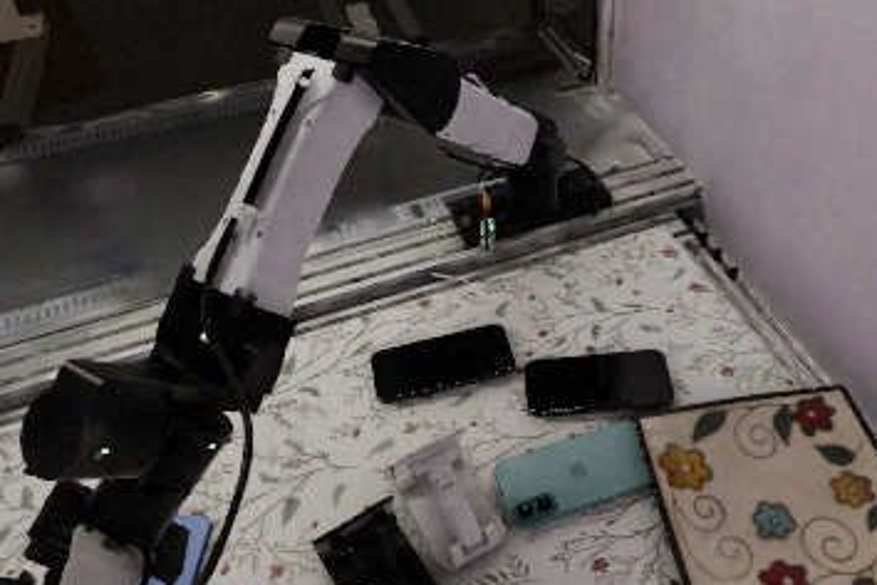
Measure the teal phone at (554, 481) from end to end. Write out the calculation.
Real span ≈ 13.7 cm
Endpoints: (503, 499), (641, 453)
Span in pixels = √((641 − 503)² + (499 − 453)²) = 145 px
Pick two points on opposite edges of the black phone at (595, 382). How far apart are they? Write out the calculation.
Real span ≈ 14.7 cm
Endpoints: (525, 389), (669, 376)
Span in pixels = √((669 − 525)² + (389 − 376)²) = 145 px
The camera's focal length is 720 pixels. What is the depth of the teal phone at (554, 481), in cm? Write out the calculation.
Depth = focal length × real span / span in pixels = 720 × 13.7 / 145 = 68.0 cm
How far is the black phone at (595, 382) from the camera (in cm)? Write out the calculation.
Depth = focal length × real span / span in pixels = 720 × 14.7 / 145 = 73.0 cm
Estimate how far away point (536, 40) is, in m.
1.22
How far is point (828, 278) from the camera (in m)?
0.76
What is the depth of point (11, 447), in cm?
73.0
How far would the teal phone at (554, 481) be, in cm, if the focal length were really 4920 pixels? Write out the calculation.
Depth = focal length × real span / span in pixels = 4920 × 13.7 / 145 = 464.9 cm
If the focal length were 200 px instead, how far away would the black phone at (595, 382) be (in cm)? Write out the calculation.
Depth = focal length × real span / span in pixels = 200 × 14.7 / 145 = 20.3 cm
